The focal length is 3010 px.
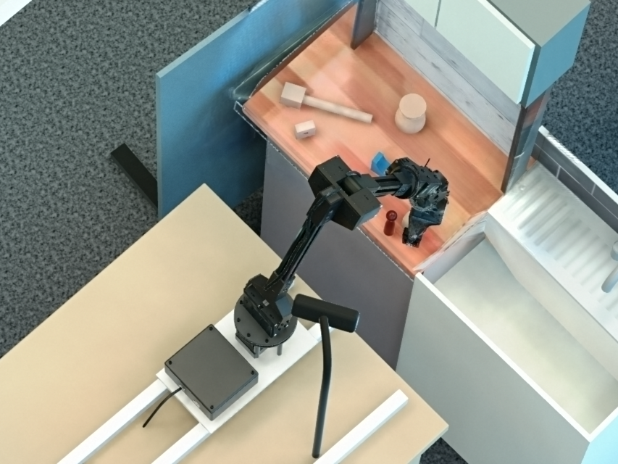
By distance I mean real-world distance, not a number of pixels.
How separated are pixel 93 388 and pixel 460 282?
0.62m

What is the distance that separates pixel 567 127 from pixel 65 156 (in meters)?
0.86

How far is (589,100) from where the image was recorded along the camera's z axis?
16.998ft

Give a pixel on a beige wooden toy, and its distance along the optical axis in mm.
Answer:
[292, 98], 4549 mm

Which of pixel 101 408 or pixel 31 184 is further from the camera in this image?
pixel 31 184

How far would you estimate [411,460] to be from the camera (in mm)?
4348

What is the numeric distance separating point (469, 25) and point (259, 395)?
0.67m

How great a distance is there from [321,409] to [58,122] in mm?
1173

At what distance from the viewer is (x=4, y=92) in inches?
202.48

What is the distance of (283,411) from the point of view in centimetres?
436.6

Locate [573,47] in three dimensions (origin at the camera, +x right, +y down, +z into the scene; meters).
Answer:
(0.360, -0.251, 4.093)

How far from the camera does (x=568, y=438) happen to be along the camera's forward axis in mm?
4459

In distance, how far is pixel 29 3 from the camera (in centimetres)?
520.6

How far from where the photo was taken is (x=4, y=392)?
4360mm

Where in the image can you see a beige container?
(413, 107)

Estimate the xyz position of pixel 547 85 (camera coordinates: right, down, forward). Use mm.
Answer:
(328, -201, 4142)

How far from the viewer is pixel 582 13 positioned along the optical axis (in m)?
3.99

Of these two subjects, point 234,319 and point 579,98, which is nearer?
point 234,319
